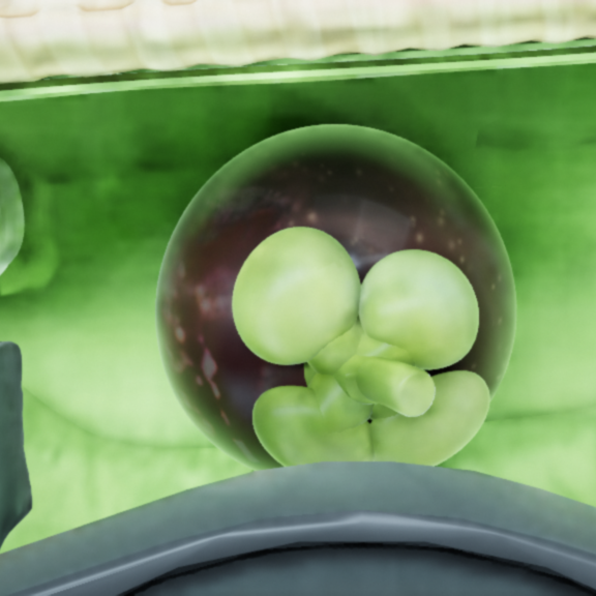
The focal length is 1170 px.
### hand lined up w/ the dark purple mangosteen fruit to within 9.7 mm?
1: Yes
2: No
2

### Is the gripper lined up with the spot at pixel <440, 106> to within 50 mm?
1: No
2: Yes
2

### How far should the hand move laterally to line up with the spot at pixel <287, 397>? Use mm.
14 mm to the left

